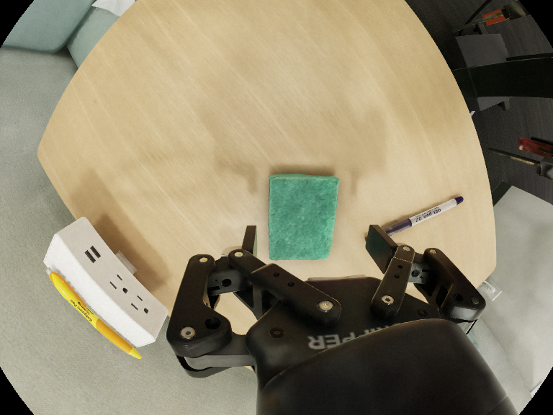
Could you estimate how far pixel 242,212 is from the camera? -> 210 millimeters.
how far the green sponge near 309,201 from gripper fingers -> 28 millimeters.
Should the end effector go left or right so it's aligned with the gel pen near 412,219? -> Right.
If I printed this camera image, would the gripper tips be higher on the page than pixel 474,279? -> Yes.
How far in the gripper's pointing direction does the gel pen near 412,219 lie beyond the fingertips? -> 32 millimeters.
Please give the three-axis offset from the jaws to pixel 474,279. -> Right by 327 millimeters, down by 137 millimeters, forward by 39 millimeters.
